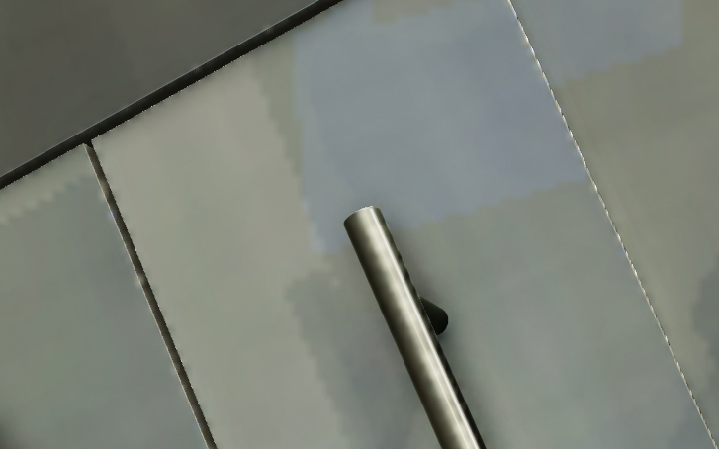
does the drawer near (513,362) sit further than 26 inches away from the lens yes
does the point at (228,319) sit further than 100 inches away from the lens no
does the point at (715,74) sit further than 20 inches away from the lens yes
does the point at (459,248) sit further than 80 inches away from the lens no
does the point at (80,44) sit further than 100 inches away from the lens no
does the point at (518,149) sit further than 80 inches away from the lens no
